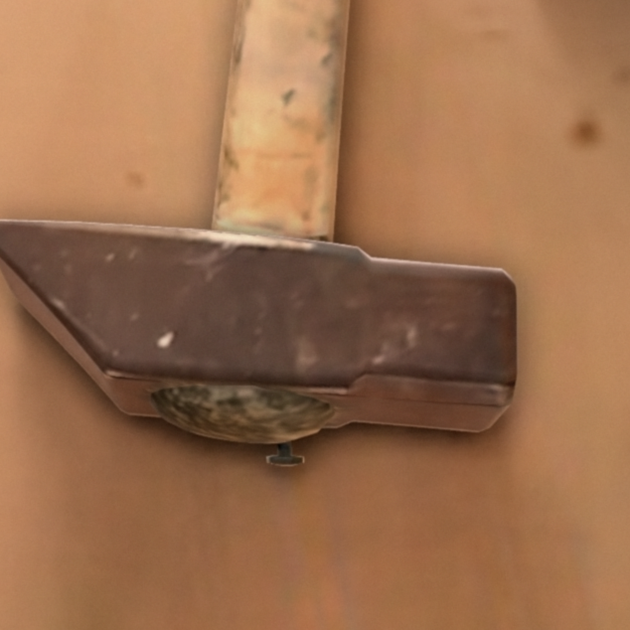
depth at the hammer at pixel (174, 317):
4.7 inches.
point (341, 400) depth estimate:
4.8 inches.
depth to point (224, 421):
4.8 inches.
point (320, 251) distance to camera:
4.9 inches.
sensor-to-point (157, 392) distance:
4.8 inches.
